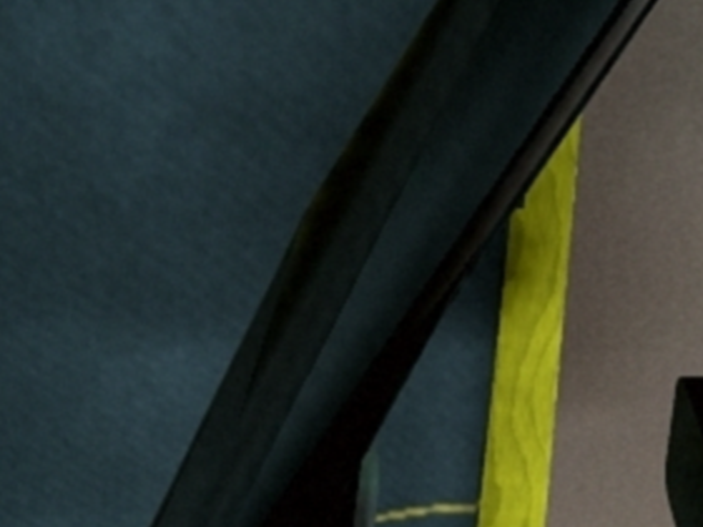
Q: What is the direct line distance between the spot at pixel column 415, row 415 and the spot at pixel column 598, row 382 in centimetres? Round it.
A: 13 centimeters
Q: I'm wondering how far the spot at pixel column 174, row 239 is from the spot at pixel column 96, row 79. In centimetres, please. Round it.
A: 3 centimeters
Q: Tell me the distance between the camera and the spot at pixel column 598, row 382. In centimetres, please. Round it.
A: 29 centimeters
Q: Where along the depth axis is the spot at pixel column 96, row 79, counting from the camera in centimetres? Round it.
A: 14 centimeters
Q: Now determine: the spot at pixel column 362, row 340 or the spot at pixel column 179, row 452, which is farther from the camera?
A: the spot at pixel column 179, row 452
Q: Please tell me the depth of the spot at pixel column 415, row 415 as seen from the camera. In centimetres, please. Round it.
A: 17 centimeters
Q: How far into the scene is the spot at pixel column 174, row 239, counting from the camera in centimetres? Round it.
A: 15 centimeters
Q: Now find how far the spot at pixel column 362, row 340 is from the spot at pixel column 179, row 452. In centimetres, please. Round it.
A: 16 centimeters
